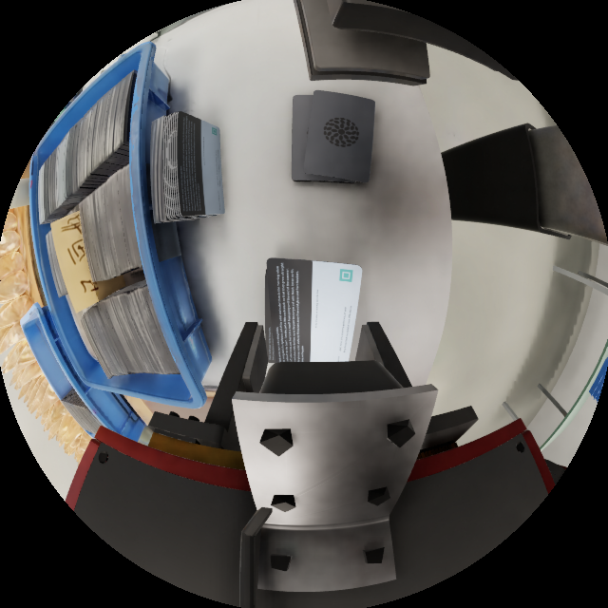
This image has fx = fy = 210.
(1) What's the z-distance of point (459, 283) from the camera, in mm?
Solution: 970
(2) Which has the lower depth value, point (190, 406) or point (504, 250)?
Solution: point (190, 406)
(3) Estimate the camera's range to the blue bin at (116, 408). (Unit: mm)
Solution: 248
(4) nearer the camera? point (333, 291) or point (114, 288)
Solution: point (333, 291)
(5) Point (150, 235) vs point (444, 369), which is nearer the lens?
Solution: point (150, 235)
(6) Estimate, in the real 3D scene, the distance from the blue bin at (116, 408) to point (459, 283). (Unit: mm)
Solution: 1438
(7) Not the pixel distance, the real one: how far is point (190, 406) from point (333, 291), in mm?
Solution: 178
